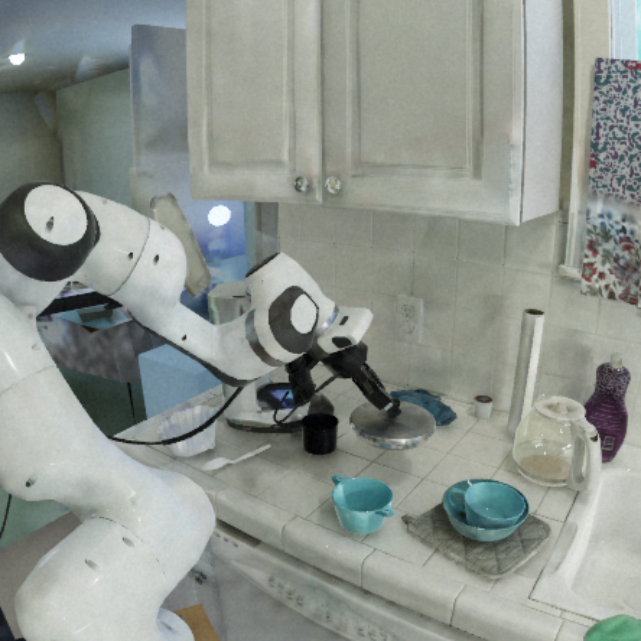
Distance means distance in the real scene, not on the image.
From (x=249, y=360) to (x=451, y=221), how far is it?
653mm

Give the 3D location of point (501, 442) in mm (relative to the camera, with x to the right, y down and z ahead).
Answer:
(386, 256, 1142)

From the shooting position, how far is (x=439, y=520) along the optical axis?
884 mm

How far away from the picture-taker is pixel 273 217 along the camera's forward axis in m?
1.529

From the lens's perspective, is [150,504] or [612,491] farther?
[612,491]

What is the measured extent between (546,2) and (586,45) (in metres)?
0.142

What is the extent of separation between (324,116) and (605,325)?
0.711m

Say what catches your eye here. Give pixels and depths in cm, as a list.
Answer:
- grey quilted pot holder [493, 562]: 77.1 cm
- metal pot lid [410, 425]: 97.0 cm
- glass coffee pot [555, 436]: 93.8 cm

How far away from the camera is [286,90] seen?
1052 millimetres

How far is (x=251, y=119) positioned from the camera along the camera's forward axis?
3.662ft

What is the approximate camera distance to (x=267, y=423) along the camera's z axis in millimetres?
1188

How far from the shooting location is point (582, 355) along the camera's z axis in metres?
1.137

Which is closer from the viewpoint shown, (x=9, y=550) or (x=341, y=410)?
(x=341, y=410)

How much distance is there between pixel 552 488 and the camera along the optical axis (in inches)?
38.07

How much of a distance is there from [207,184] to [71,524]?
1780mm

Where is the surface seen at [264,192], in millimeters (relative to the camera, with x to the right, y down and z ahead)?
(-114, -264, 1145)

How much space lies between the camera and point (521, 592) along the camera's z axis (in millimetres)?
718

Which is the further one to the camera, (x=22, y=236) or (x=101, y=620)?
(x=22, y=236)
